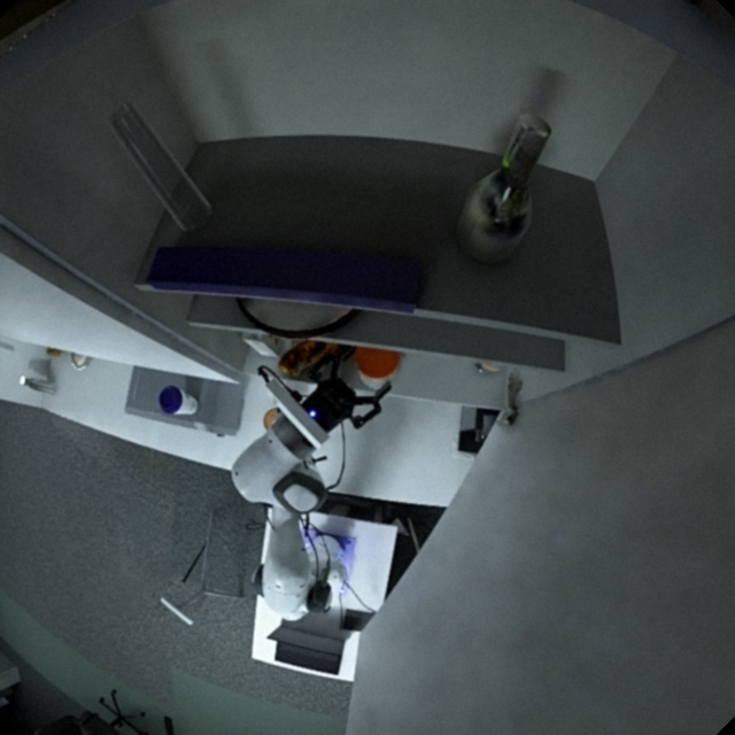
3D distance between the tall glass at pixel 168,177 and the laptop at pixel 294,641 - 163.0cm.
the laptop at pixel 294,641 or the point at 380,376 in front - The point at 380,376.
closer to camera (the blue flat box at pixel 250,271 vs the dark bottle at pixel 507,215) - The dark bottle.
